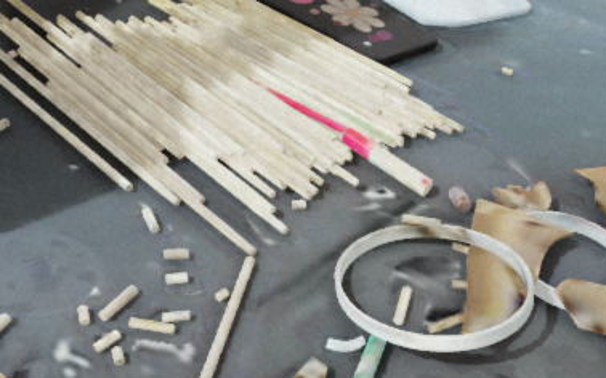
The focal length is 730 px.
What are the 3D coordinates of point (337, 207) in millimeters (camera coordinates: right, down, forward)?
(20, 10, 411)

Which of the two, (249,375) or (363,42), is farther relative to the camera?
(363,42)

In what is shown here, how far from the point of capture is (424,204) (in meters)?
0.421

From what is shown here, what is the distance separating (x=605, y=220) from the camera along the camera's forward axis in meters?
0.426

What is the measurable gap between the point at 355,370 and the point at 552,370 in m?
0.094

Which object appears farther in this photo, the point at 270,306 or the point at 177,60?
the point at 177,60

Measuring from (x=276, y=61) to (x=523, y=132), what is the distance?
17.7 centimetres

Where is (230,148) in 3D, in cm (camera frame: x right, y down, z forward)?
(-4.2, -2.4, 43.0)

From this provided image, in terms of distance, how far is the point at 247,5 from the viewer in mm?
566

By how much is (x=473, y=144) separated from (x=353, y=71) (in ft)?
0.332

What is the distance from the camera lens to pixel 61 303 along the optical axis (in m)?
0.339

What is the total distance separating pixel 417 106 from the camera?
49.0 cm

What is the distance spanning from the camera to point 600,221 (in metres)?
0.424

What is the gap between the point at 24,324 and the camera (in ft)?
1.074

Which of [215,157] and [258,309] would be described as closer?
[258,309]

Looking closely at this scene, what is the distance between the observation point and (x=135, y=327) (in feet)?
1.078

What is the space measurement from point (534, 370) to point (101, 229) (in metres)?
0.225
